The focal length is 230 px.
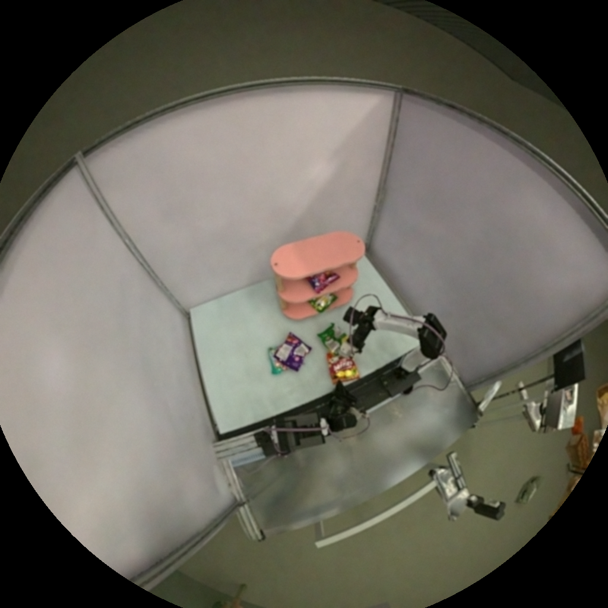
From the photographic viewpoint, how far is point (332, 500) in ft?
2.27

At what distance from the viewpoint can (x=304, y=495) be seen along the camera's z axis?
2.323ft

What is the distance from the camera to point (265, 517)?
0.65m

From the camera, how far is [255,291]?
4.073 ft

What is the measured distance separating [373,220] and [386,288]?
1.312ft

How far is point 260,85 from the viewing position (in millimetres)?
450

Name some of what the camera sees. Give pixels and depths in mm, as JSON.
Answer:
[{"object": "purple candy bag", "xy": [296, 355], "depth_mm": 995}, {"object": "green yellow candy bag", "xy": [335, 341], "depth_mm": 1035}]

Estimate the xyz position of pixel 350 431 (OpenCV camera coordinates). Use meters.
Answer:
(0.199, 0.551, 0.856)

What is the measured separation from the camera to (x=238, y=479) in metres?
0.74

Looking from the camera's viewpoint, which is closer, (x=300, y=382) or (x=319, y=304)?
(x=300, y=382)

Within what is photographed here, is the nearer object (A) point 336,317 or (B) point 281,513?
(B) point 281,513

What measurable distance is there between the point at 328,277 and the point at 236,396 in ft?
2.26

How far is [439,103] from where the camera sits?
0.46 meters

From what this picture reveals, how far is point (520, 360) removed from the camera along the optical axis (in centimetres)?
55.0

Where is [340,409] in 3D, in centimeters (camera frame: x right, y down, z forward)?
(14.2, 41.1, 80.2)

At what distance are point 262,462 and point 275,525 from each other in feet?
1.04

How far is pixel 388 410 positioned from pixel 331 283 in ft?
2.10

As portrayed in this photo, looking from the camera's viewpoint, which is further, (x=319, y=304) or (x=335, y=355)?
(x=319, y=304)
